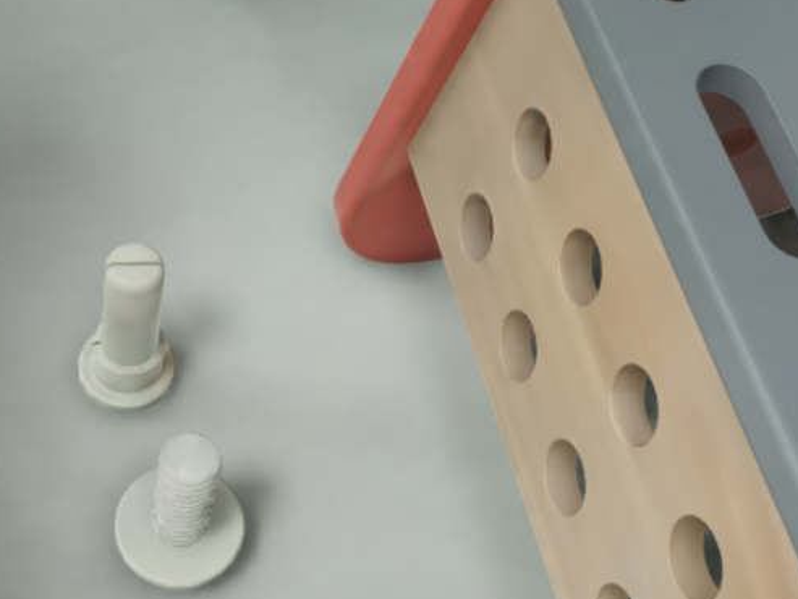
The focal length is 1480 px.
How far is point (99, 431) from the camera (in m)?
0.42
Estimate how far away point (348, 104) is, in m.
0.50
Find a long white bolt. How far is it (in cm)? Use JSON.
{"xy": [199, 522], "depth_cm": 37.6}
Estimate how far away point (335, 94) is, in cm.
50.5
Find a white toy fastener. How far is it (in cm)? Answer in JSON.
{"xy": [128, 335], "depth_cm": 39.7}
